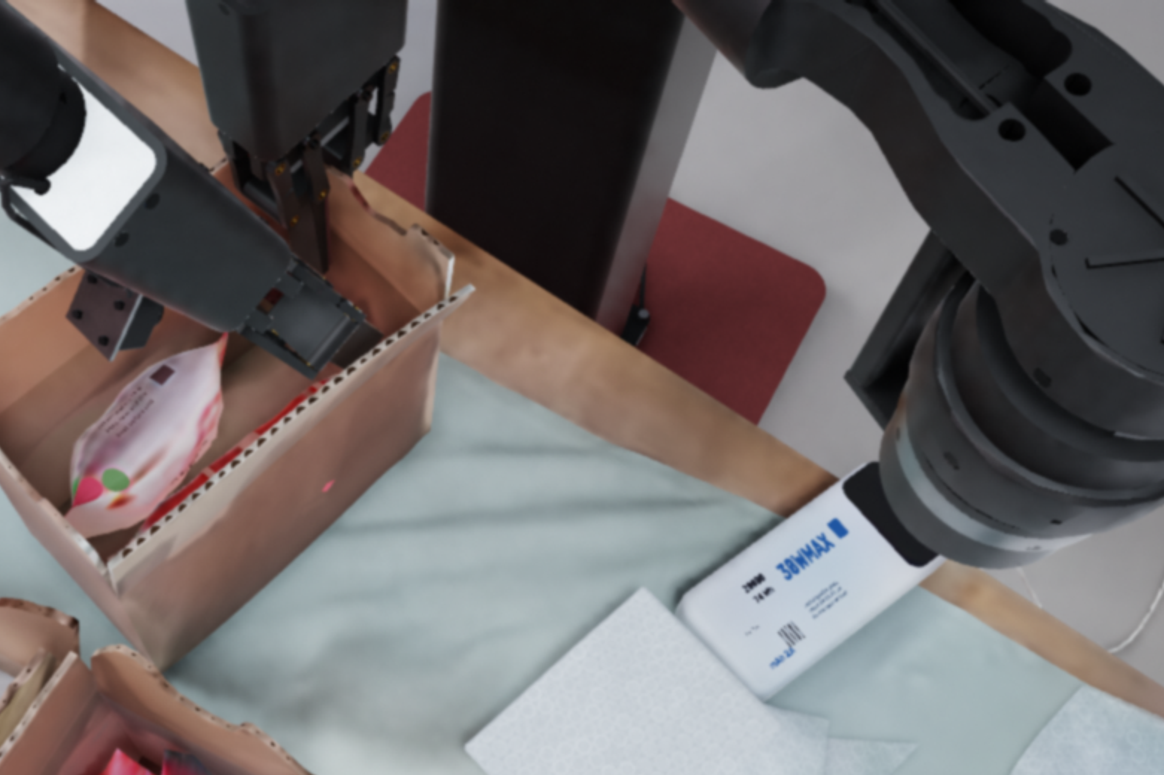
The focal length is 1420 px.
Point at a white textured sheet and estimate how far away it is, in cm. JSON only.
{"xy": [659, 695], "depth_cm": 72.9}
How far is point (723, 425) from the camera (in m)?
0.827
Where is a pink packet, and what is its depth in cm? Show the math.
Pixel: (139, 455)
Opposite edges: (116, 399), (190, 466)
Apparent span = sqrt((190 - 116)**2 + (466 - 399)**2) = 100 px
Physical span ~ 5.2 cm
Depth = focal length * physical span / apparent span = 1420 * 5.2 / 100 = 73.8 cm
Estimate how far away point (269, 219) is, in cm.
72.6
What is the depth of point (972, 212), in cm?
32.6
